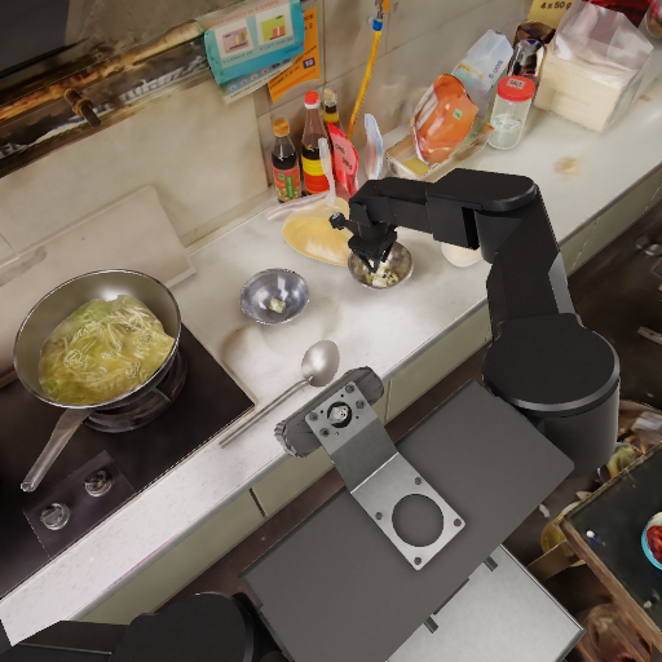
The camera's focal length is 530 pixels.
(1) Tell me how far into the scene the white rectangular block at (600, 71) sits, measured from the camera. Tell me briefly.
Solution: It's about 140.5 cm away.
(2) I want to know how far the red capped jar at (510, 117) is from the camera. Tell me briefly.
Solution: The camera is 138.2 cm from the red capped jar at (510, 117).
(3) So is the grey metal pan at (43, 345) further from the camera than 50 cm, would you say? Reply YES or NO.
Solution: YES
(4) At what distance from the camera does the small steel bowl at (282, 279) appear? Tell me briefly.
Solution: I'd estimate 118.8 cm.
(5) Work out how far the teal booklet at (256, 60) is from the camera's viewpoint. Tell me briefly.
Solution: 106.8 cm, roughly.
